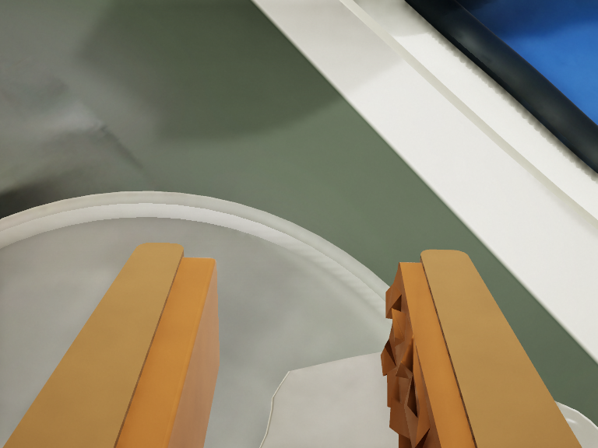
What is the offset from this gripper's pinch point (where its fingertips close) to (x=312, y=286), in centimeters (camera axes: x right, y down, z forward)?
(0.3, 0.6, 9.6)

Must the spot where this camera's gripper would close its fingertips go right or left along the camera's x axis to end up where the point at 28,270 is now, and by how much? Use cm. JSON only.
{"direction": "left", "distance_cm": 6.3}

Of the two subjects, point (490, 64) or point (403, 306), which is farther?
point (490, 64)

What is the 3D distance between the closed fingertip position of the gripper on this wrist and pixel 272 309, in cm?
9.5

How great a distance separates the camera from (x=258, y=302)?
16.1cm

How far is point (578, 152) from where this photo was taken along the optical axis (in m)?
0.228

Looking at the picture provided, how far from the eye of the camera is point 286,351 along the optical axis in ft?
0.518

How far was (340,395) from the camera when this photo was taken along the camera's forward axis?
0.106 m

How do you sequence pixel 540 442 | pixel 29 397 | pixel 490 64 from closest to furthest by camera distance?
pixel 540 442 < pixel 29 397 < pixel 490 64

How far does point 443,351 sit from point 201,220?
121 millimetres

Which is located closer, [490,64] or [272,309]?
[272,309]

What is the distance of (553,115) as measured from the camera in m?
0.231

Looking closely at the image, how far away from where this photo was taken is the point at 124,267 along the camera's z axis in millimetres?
61

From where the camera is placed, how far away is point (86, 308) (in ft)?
0.527

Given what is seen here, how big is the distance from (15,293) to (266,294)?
5.8 cm

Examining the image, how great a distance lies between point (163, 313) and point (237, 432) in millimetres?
104

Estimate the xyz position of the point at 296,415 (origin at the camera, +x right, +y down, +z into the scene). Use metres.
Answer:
(0.000, 0.028, 0.104)

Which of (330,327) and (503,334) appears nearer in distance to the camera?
(503,334)

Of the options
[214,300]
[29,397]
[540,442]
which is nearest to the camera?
[540,442]

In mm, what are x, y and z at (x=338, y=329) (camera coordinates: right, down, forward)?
(9, 24, 160)

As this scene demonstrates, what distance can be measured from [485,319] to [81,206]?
0.129m

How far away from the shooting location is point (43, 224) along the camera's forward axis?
0.542ft

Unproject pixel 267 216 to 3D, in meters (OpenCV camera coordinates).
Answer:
(-0.007, -0.002, 0.165)

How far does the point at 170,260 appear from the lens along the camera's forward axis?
0.062 metres

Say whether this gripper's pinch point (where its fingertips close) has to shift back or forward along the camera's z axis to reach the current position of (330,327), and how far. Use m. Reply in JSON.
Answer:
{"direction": "forward", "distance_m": 0.093}

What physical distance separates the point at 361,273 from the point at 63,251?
0.070 m
